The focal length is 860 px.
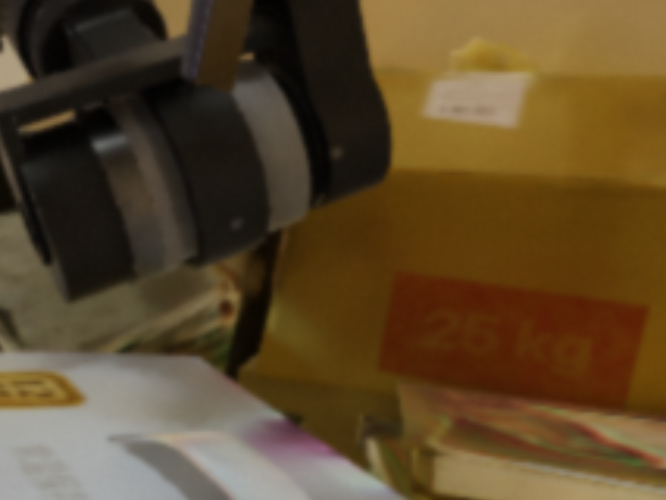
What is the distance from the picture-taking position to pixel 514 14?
0.954 m

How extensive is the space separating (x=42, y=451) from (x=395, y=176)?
1.681 ft

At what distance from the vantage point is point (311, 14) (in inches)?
14.11

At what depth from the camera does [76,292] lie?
343mm

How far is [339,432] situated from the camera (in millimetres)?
739

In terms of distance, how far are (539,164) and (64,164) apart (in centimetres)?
46.0

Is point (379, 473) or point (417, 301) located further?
point (417, 301)

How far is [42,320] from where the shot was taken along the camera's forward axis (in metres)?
0.464

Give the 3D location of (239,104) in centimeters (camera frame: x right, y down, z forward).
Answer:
(-4.0, -6.0, 35.5)

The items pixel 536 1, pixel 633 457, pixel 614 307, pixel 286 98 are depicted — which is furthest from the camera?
pixel 536 1

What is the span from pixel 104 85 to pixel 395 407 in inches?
18.29

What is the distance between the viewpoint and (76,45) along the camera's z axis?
41.6 centimetres

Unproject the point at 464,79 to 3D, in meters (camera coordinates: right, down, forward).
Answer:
(0.111, -0.147, 0.768)

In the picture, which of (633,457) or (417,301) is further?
(417,301)

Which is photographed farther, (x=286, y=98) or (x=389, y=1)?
(x=389, y=1)

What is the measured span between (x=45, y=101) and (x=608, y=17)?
754 mm

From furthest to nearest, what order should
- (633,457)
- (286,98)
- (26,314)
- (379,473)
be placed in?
(379,473) → (633,457) → (26,314) → (286,98)

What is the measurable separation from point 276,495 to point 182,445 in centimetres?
2.9

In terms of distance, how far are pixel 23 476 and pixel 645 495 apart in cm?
41.8

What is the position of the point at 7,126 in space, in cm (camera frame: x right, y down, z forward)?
(-12.4, -4.7, 31.8)

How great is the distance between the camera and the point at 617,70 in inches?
37.06

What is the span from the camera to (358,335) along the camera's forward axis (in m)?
0.727

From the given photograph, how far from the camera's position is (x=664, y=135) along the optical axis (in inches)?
27.90
